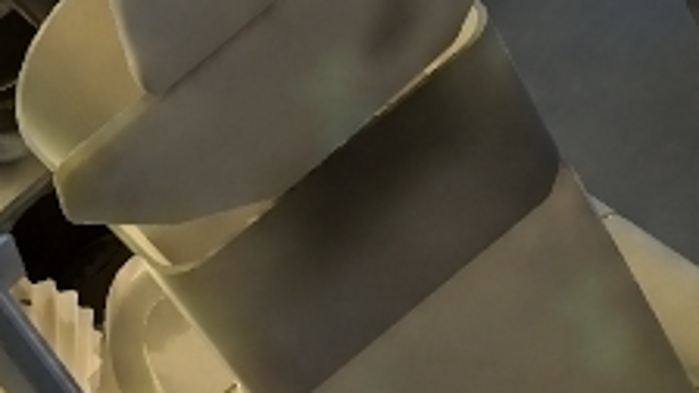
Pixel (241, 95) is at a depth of 1.3 m.
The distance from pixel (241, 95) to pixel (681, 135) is 1.9 m.
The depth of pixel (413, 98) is 1.4 m.
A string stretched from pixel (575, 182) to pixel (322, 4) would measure 0.2 m.
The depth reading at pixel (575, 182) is 1.5 m.
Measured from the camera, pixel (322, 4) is 1.3 m away.
